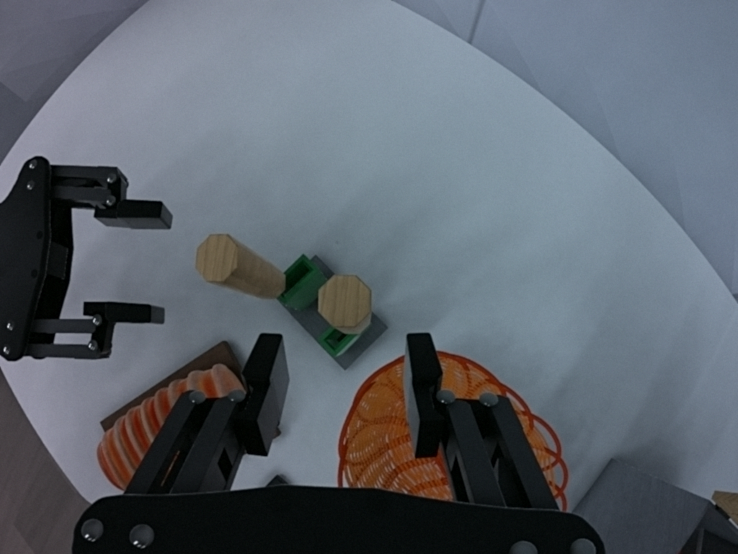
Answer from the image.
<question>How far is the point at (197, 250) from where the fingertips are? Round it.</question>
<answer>6 centimetres</answer>
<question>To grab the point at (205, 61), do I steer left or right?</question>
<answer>left</answer>
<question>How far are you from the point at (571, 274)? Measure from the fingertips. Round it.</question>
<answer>24 centimetres</answer>
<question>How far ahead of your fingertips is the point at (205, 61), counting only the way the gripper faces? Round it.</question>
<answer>30 centimetres</answer>
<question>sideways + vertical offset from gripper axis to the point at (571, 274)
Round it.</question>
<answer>right 17 centimetres, then down 5 centimetres</answer>
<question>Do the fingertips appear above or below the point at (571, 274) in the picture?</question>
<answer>below</answer>
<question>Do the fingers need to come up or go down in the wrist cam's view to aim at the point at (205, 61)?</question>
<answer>up</answer>
